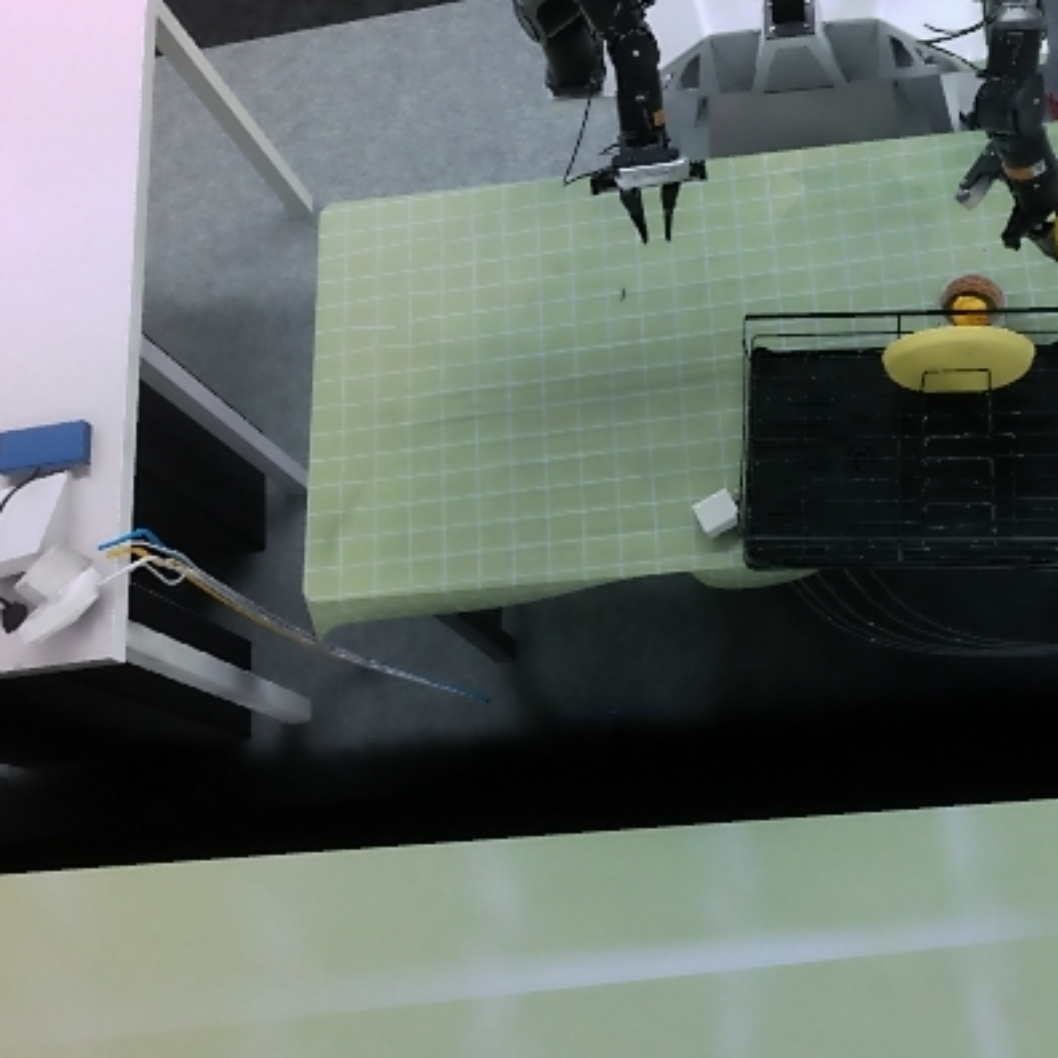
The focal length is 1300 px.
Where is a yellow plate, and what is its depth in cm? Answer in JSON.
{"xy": [923, 351], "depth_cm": 153.8}
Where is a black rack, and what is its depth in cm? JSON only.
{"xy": [768, 471], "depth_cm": 168.8}
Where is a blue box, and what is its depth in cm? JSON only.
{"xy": [17, 460], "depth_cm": 177.5}
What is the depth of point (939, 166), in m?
1.803
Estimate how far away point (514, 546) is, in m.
1.719
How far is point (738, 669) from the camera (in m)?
2.311
